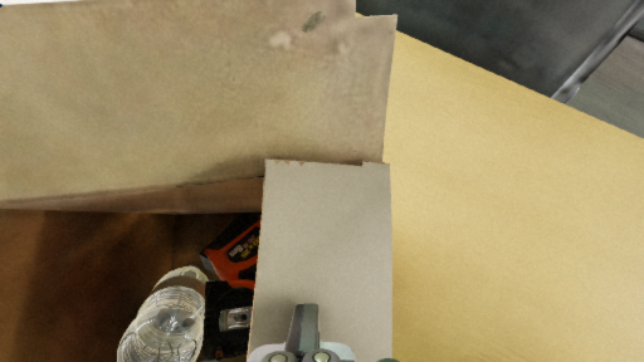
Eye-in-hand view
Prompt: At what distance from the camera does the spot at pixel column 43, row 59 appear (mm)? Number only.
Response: 110

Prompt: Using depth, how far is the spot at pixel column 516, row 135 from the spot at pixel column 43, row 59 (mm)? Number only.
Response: 519

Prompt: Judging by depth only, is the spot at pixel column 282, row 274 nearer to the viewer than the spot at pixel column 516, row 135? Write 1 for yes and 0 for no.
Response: 1

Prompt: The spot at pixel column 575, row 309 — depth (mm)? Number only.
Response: 364

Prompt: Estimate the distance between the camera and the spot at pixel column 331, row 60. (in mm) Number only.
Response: 130

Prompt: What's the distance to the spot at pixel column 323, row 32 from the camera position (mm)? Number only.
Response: 122

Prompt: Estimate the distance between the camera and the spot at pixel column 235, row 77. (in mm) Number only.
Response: 127

